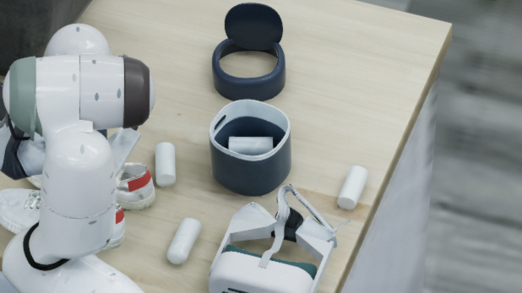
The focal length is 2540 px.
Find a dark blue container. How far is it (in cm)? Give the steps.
Position in the image: (243, 177)
Edges: (250, 99), (250, 196)
Apparent span = 196 - 99 = 97 px
Real span ≈ 17.2 cm
Distance from the camera = focal length * real span / apparent span = 2540 * 17.2 / 97 = 450.4 cm
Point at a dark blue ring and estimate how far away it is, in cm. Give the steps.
Position in the image: (257, 23)
Edges: (213, 51), (283, 51)
Apparent span = 283 - 213 = 70 px
Real span ≈ 12.7 cm
Distance from the camera = focal length * real span / apparent span = 2540 * 12.7 / 70 = 460.8 cm
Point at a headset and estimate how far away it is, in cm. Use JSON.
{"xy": [274, 273], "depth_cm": 422.3}
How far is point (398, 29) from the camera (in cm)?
475.3
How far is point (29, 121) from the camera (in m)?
3.65
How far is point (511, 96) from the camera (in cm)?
583.7
